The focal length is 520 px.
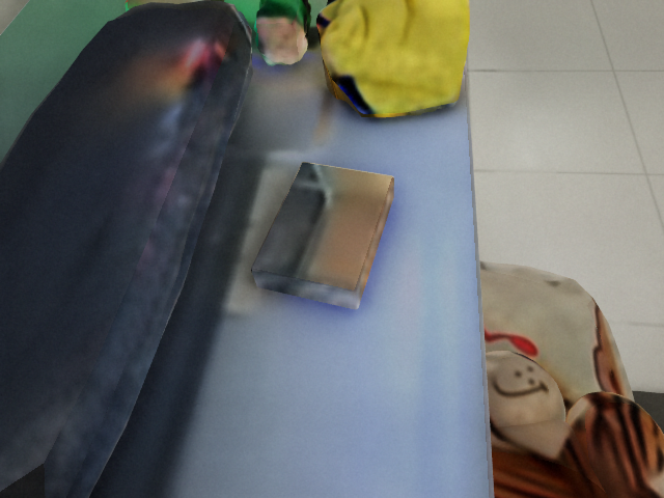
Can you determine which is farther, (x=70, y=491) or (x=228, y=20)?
(x=228, y=20)

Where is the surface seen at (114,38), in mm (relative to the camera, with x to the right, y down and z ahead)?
(-154, -149, 369)

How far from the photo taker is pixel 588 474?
14.81 inches

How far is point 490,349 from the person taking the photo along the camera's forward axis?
52.8 cm

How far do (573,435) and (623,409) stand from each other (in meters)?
0.043

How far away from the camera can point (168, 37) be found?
0.363 meters

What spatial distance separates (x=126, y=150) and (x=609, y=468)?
0.390 metres

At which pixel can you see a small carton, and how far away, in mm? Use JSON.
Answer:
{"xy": [343, 221], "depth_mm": 282}

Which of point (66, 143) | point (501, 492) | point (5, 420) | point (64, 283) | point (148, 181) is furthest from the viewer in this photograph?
point (501, 492)

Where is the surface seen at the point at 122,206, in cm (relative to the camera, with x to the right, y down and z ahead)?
(-10.8, -2.2, 26.7)

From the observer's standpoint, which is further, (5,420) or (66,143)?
(66,143)

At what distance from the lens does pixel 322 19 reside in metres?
0.362

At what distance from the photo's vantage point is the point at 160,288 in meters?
0.253

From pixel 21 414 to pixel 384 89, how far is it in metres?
0.274

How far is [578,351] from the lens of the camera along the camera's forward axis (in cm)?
55.7

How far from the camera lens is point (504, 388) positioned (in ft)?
1.388

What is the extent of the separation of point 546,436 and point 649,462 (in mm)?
69

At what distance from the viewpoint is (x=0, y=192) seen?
0.285m
